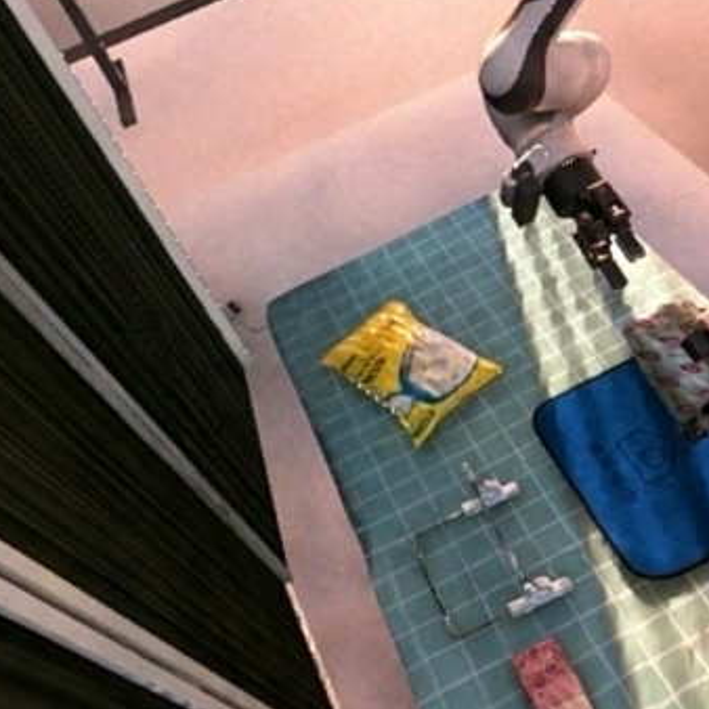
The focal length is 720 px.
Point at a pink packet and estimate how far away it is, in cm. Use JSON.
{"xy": [554, 705], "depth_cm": 79.1}
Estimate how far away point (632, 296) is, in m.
1.138
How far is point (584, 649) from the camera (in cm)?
83.7
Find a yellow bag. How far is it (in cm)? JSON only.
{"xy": [405, 368], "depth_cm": 109.8}
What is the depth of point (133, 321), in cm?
131.1
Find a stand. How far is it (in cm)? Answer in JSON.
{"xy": [538, 586], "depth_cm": 84.0}
